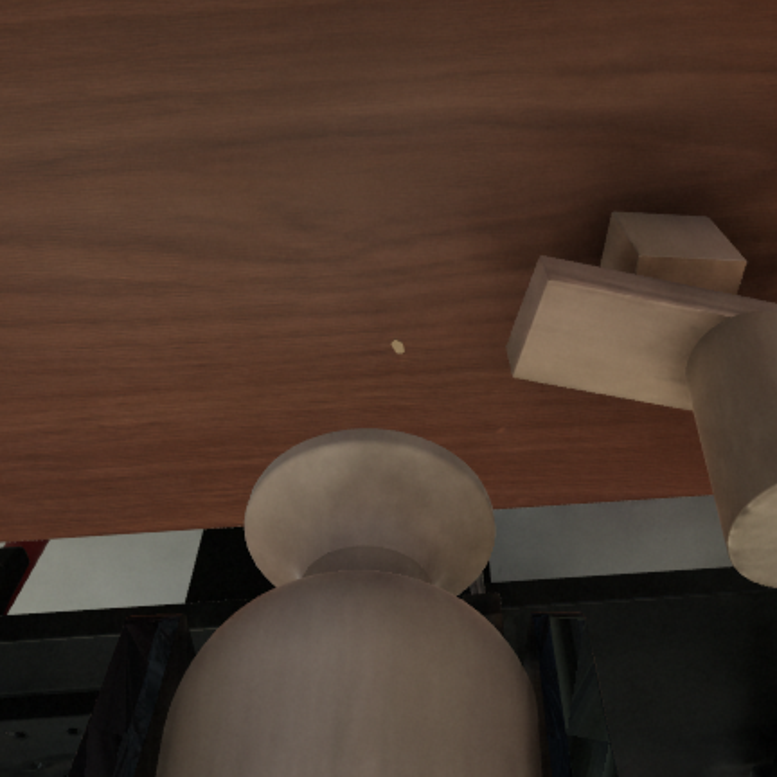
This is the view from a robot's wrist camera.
Robot, is the long wooden plank block at column 560, row 330 under 0.21m from your finger tips? Answer yes or no.

yes

How far away along the pointing direction is the small wooden block at column 632, row 234 from the gripper fingertips? I need it in m. Leave out the unit.

0.124

How far is the small wooden block at column 632, row 234 laterally from where the fingertips are? I need it in m. Leave out the unit. Use signs: + is right.

+0.065

